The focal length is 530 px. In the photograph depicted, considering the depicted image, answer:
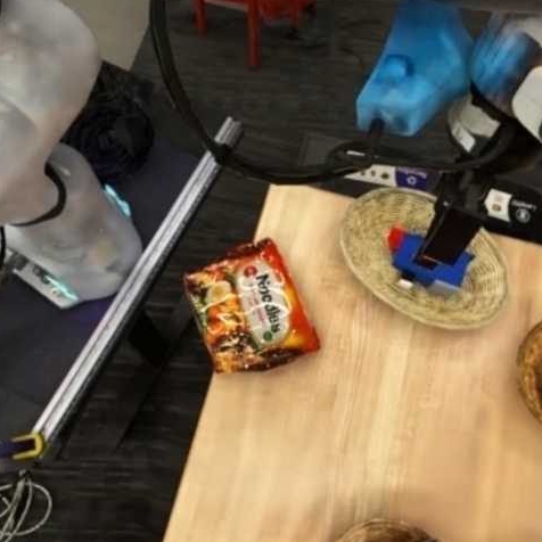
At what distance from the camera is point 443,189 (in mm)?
418

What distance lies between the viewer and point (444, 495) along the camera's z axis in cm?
61.4

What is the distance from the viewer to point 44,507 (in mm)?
1520

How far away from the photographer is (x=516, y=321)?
69.5 cm

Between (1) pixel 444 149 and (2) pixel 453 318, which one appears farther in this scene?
(1) pixel 444 149

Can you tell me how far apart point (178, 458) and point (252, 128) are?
117.9 cm

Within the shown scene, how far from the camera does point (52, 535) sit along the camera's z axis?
4.900ft

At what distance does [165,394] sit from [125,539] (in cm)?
41.9

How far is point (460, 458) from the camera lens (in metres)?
0.630

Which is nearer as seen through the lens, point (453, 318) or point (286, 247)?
point (453, 318)

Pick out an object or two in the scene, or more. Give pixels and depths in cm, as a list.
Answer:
- pale oval basket [348, 249]: 68.5 cm
- brown wicker basket [528, 351]: 61.3 cm

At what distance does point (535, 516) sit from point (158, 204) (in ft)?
2.242

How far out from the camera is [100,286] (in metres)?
0.774

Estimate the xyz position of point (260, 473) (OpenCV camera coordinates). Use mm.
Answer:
(-13, 242, 621)

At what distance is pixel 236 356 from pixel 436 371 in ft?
0.853

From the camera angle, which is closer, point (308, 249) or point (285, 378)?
point (285, 378)

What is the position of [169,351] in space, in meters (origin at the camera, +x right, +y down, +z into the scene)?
(-0.310, 0.247, 1.625)

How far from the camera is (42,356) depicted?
76.7 centimetres
